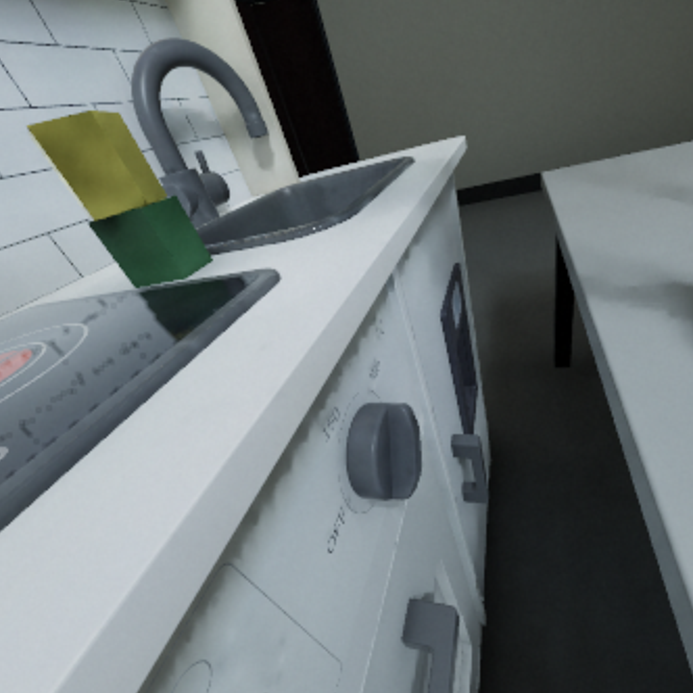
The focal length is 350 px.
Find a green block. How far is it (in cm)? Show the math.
Position in the image: (159, 234)
Edges: (117, 261), (189, 220)
Size in the image = √((189 − 117)² + (261 − 220)²) = 83 px
Real size ≈ 4.5 cm
Depth = focal length × real size ÷ size in the image = 350 × 4.5 ÷ 83 = 19.0 cm
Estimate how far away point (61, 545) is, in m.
0.06
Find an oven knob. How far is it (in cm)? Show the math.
Position in the image: (378, 439)
Edges: (384, 403), (384, 500)
Size in the image = 500 − 403 = 97 px
Real size ≈ 3.7 cm
Depth = focal length × real size ÷ size in the image = 350 × 3.7 ÷ 97 = 13.4 cm
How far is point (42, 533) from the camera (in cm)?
6.5
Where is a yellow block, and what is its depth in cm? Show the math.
Position in the image: (86, 172)
Edges: (62, 181), (133, 139)
Size in the image = √((133 − 62)² + (181 − 139)²) = 82 px
Real size ≈ 3.9 cm
Depth = focal length × real size ÷ size in the image = 350 × 3.9 ÷ 82 = 16.6 cm
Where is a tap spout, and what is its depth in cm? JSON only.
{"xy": [207, 61], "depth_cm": 32.7}
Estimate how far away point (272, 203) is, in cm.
40.4
